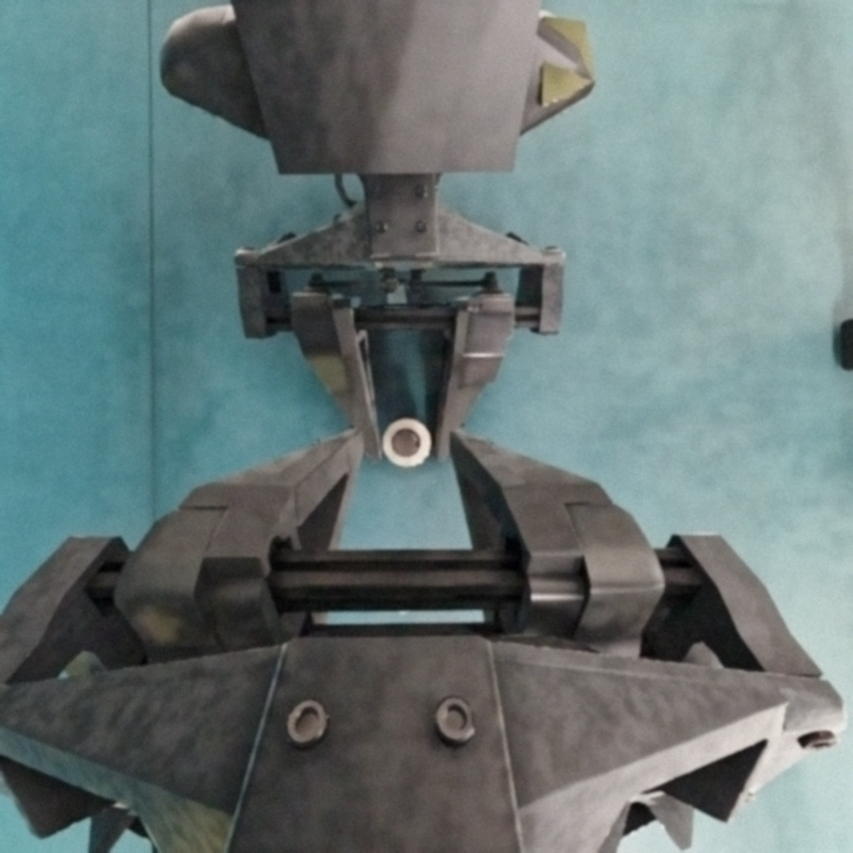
The Euclidean distance from the gripper fingertips to point (x=559, y=339) is 13.7 centimeters.
Ignoring sideways offset, point (x=29, y=289) is ahead of the fingertips along the tool axis by 11.2 centimeters.
Looking down the gripper's axis, the fingertips are behind point (x=253, y=304) by 4.3 centimeters.
To line up with point (x=29, y=289), the gripper must shift left.
Laterally, point (x=253, y=304) lies away from the gripper tips by 6.9 centimeters left.
